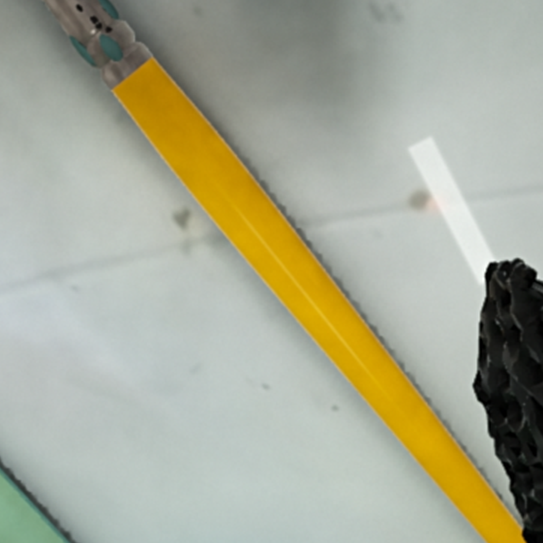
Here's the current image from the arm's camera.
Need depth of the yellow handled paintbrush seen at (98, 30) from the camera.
~12.3 cm
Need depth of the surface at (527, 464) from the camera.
~8.4 cm
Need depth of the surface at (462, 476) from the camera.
~17.8 cm
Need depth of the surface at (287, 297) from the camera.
~15.2 cm
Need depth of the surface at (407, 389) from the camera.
~16.8 cm
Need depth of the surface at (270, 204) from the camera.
~14.5 cm
